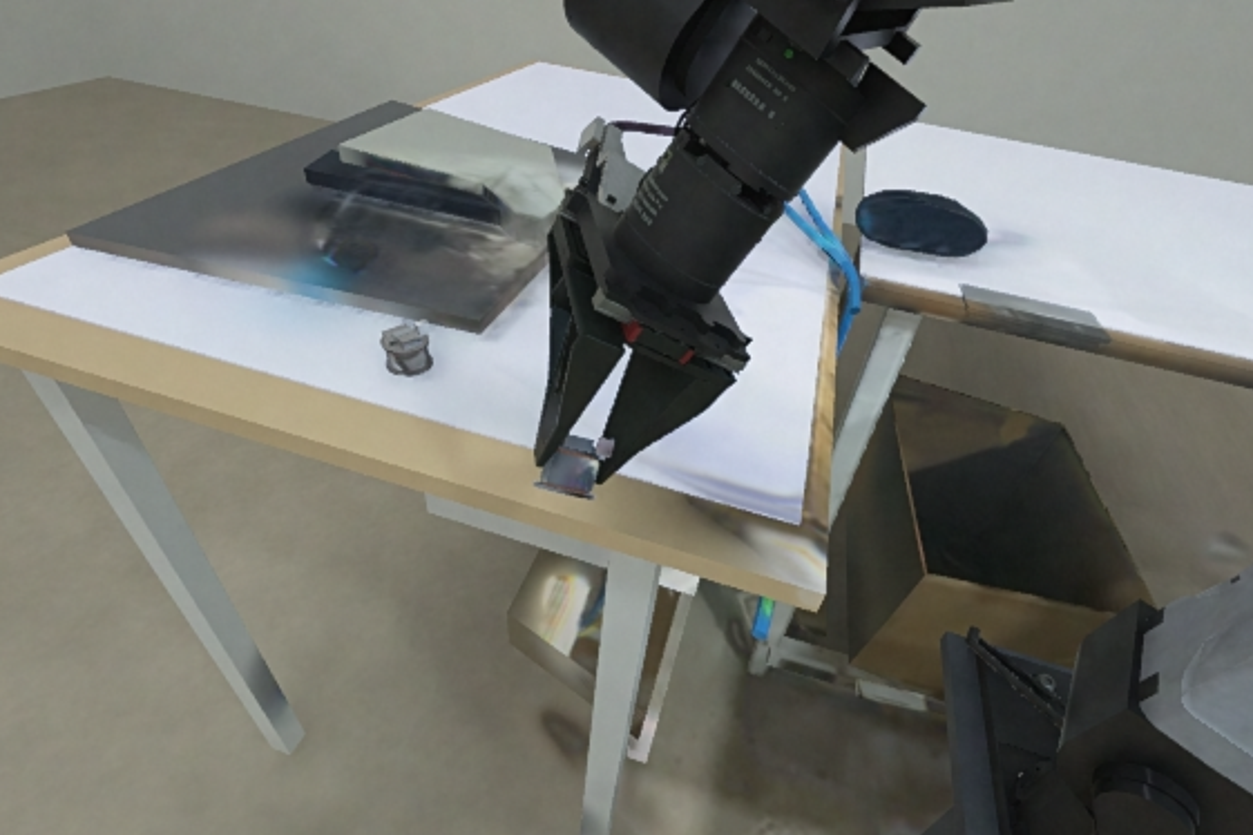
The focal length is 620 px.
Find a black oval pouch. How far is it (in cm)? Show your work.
Pixel: (959, 231)
Edge pixels: (855, 212), (986, 232)
Apparent span = √((986 − 855)² + (232 − 212)²) = 133 px
Actual span ≈ 13.4 cm
Distance = focal length × actual span ÷ apparent span = 620 × 13.4 ÷ 133 = 62.5 cm
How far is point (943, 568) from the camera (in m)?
1.209
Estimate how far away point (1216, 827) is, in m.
0.247
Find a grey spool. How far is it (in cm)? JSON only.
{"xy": [581, 463], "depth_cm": 29.1}
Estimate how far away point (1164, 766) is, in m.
0.248
